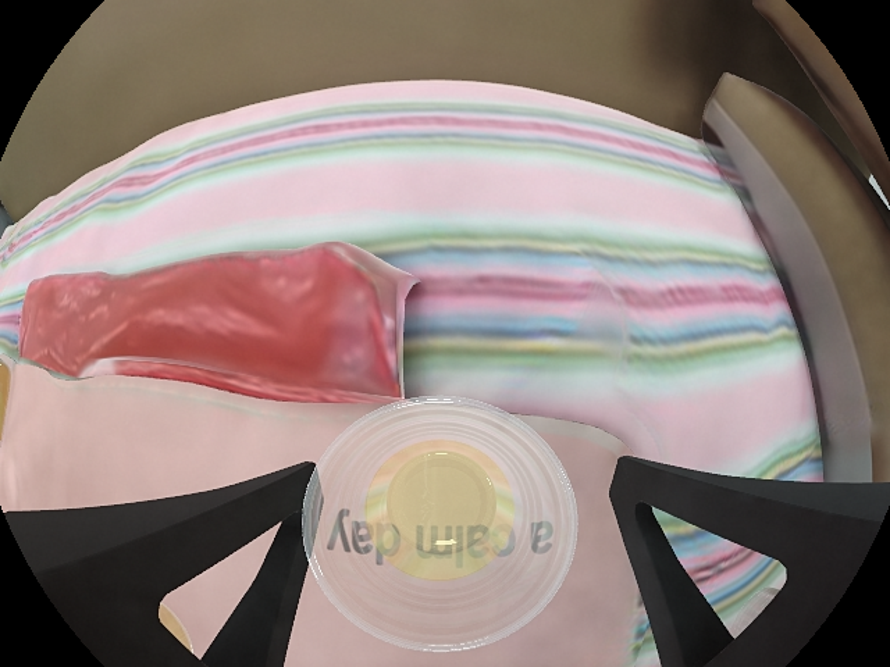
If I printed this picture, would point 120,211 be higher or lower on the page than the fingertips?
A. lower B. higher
B. higher
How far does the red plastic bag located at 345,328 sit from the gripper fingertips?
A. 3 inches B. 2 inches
A. 3 inches
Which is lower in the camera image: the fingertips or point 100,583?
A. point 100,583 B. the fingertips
A. point 100,583
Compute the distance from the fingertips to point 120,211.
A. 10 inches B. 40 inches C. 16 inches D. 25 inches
C. 16 inches
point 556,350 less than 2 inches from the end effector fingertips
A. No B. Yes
A. No
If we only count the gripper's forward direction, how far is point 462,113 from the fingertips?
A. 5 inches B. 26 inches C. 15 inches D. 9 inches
D. 9 inches
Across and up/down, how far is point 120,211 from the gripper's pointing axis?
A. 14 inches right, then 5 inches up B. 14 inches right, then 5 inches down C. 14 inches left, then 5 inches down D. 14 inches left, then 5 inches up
D. 14 inches left, then 5 inches up
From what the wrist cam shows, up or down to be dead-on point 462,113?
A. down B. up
B. up
